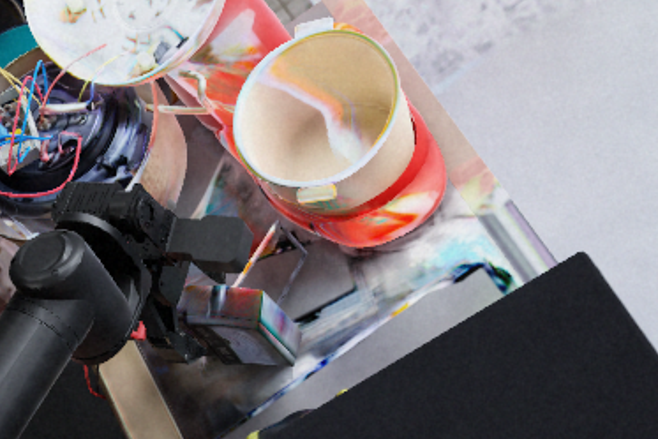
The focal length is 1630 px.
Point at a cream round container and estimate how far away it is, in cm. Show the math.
Position in the image: (343, 73)
Opposite edges: (264, 57), (391, 183)
Apparent span = sqrt((391 - 264)**2 + (183 - 57)**2) = 179 px
Real span ~ 20.1 cm
Depth = focal length * real span / apparent span = 1630 * 20.1 / 179 = 183.0 cm
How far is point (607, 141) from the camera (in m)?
2.81
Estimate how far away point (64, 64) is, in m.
1.84
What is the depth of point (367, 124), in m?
1.85
